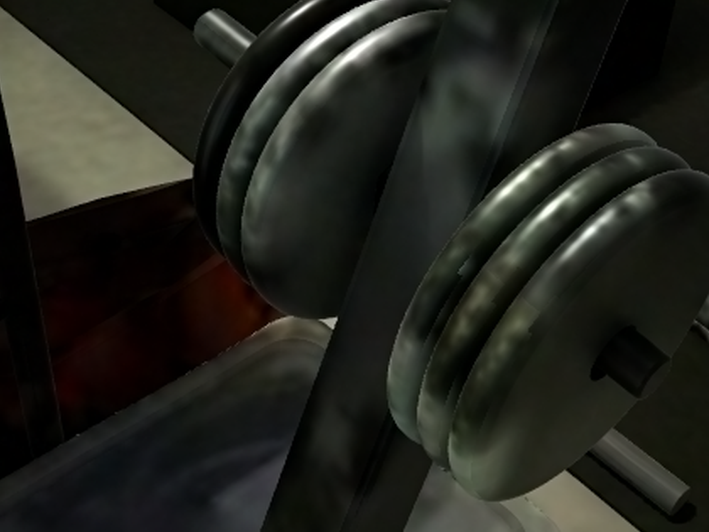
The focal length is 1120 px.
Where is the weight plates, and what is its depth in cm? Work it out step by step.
Pixel: (581, 242)
Opposite edges: (424, 449), (689, 167)
Size in pixels = √((689 − 424)² + (449 − 167)²) = 387 px
Real size ≈ 14.7 cm
Depth = focal length × real size ÷ size in pixels = 1120 × 14.7 ÷ 387 = 42.5 cm
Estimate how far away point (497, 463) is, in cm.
42.9
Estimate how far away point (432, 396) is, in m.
0.412
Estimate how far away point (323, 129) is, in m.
0.447
